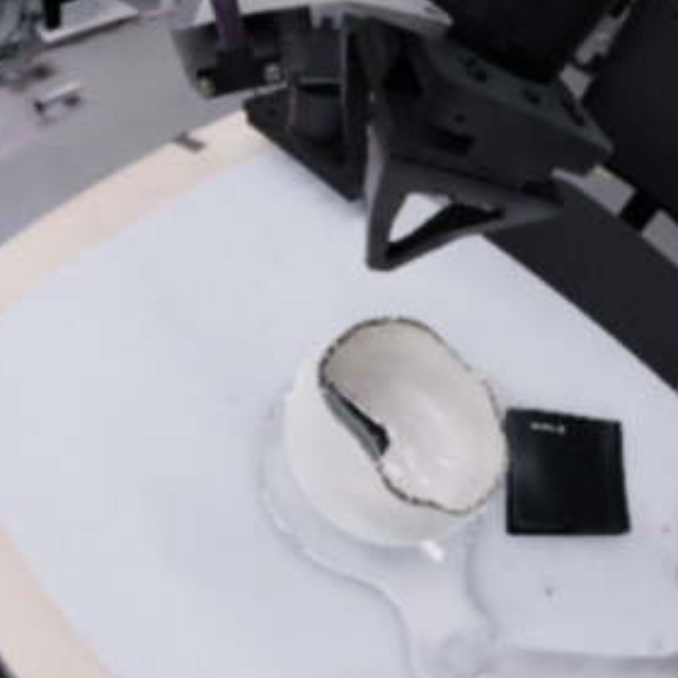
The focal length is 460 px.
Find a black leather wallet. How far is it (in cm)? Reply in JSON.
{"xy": [575, 475], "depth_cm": 32.8}
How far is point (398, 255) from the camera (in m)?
0.186
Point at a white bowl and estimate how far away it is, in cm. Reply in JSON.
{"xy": [366, 398], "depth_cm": 32.6}
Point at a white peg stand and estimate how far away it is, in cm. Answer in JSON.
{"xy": [434, 613], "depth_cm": 26.3}
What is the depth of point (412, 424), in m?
0.326
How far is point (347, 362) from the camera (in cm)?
31.1
